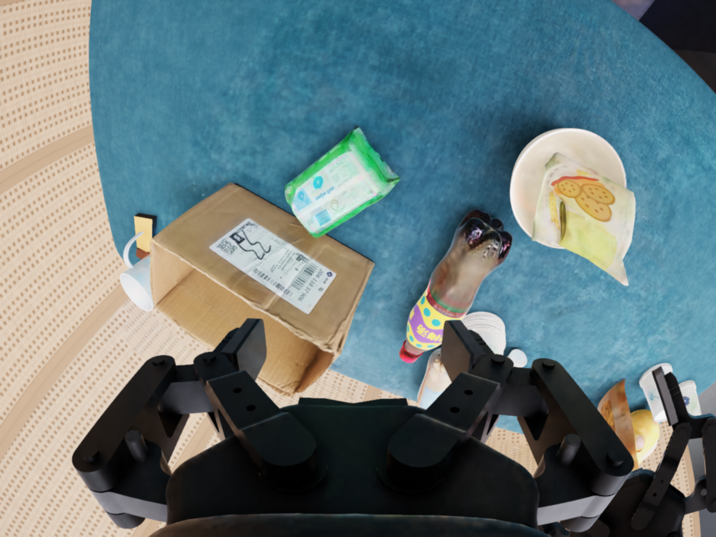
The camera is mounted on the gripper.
(1) Give me the depth of the cardboard box @ (207, 246).
a. 155 mm
b. 327 mm
Solution: b.
(2) Tell me if the mug @ (136, 283) is nearer to the camera than 230 mm.
a. No
b. Yes
Solution: a.
(3) Which sits in front relative to the camera, the point at (450, 428) or the point at (280, 262)?
a. the point at (450, 428)
b. the point at (280, 262)
Solution: a.
